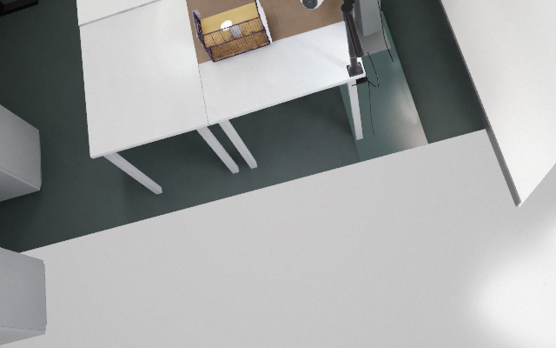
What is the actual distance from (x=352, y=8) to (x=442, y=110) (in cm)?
131.2

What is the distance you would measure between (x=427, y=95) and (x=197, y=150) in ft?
4.80

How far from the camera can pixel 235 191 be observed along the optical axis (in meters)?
3.21

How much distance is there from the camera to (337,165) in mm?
3133

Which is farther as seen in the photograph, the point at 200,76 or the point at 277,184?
the point at 277,184

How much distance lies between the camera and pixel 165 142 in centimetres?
342.3

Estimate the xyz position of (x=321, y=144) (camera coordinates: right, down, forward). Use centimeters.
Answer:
(26.1, -17.7, 319.9)

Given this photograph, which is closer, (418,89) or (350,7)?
(350,7)

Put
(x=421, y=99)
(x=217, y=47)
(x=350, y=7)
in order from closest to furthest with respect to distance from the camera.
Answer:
1. (x=350, y=7)
2. (x=217, y=47)
3. (x=421, y=99)

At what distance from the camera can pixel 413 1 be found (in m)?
3.40

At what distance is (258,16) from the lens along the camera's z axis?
8.264 feet

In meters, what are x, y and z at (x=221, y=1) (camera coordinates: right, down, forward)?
(-0.295, -0.907, 2.768)

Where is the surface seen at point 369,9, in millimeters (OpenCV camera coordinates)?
(545, -978, 3127)

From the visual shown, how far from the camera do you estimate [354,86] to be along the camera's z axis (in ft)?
8.40

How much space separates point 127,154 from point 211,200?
0.69 m

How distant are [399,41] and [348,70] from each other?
3.382 feet

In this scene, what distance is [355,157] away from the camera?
3.13 metres

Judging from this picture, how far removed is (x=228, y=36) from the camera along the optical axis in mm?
2516

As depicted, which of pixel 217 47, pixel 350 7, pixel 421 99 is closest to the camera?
pixel 350 7

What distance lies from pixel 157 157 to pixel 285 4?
1.32m

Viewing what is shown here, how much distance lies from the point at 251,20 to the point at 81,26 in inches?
41.03

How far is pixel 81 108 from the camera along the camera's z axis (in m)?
3.65

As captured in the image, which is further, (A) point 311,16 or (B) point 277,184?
(B) point 277,184
